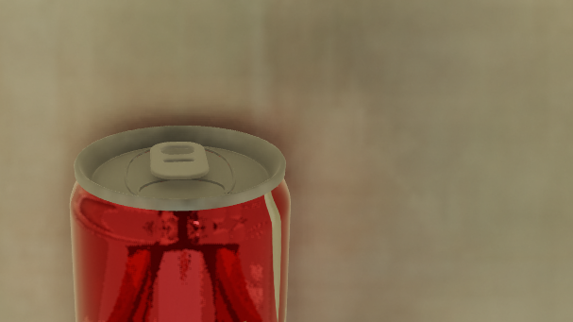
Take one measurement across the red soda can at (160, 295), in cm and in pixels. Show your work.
Actual size ≈ 5.2 cm
Endpoints: (74, 295), (286, 295)
Size in the image = 286 - 74 = 212 px
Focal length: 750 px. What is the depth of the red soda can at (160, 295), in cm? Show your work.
Depth = focal length * actual size / size in the image = 750 * 5.2 / 212 = 18.4 cm
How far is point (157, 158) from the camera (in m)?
0.192
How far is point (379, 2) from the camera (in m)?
0.209
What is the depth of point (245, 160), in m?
0.198
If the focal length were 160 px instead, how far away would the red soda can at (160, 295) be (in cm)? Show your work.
Depth = focal length * actual size / size in the image = 160 * 5.2 / 212 = 3.9 cm
